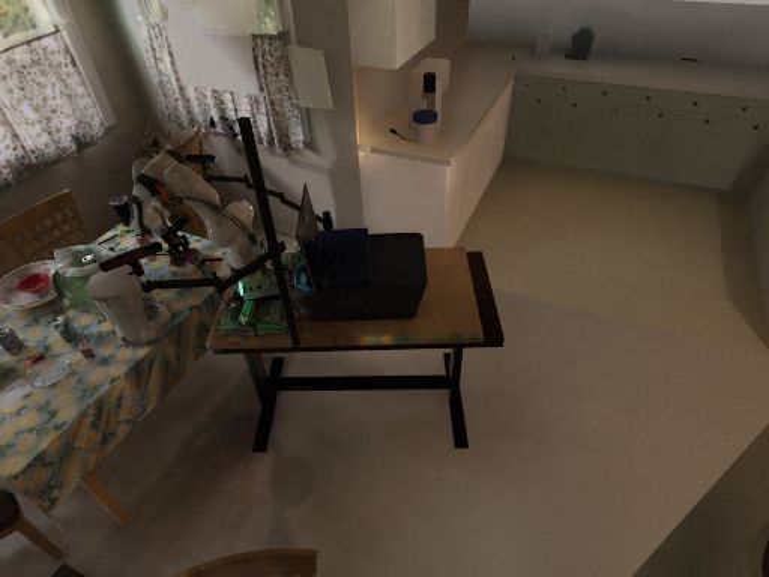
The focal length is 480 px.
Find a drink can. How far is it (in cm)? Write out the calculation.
Location: (68, 332)
Opposite edges: (57, 317), (75, 342)
Span in the image = √((75 − 57)² + (342 − 317)²) = 31 px
Actual span ≈ 13.0 cm
Depth = focal length × actual span ÷ span in the image = 480 × 13.0 ÷ 31 = 201.3 cm
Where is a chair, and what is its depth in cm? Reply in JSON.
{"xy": [41, 214], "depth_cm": 262.3}
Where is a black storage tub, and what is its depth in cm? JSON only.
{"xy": [391, 250], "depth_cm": 208.4}
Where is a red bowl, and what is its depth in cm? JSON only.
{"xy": [30, 283], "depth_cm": 236.1}
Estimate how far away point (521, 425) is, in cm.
257.1
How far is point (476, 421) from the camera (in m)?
2.601
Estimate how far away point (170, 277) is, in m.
2.410
